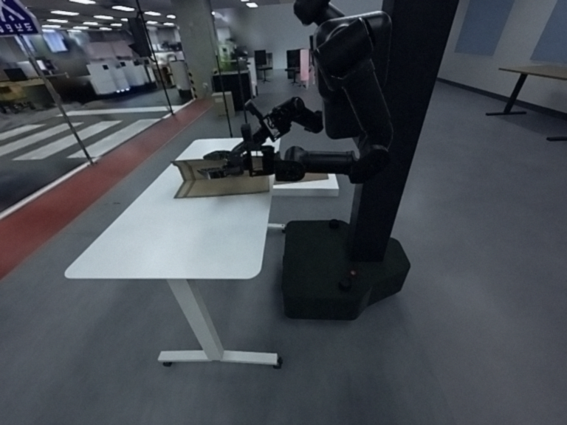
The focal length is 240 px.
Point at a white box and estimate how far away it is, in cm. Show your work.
Location: (319, 188)
Edge pixels: (277, 185), (337, 185)
Apparent size = 337 - 277 = 60 px
Physical size ≈ 62.1 cm
Distance = focal length * physical size / apparent size = 240 * 62.1 / 60 = 248.4 cm
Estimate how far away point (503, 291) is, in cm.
145.4
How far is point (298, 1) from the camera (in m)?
0.69
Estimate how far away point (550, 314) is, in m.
1.32
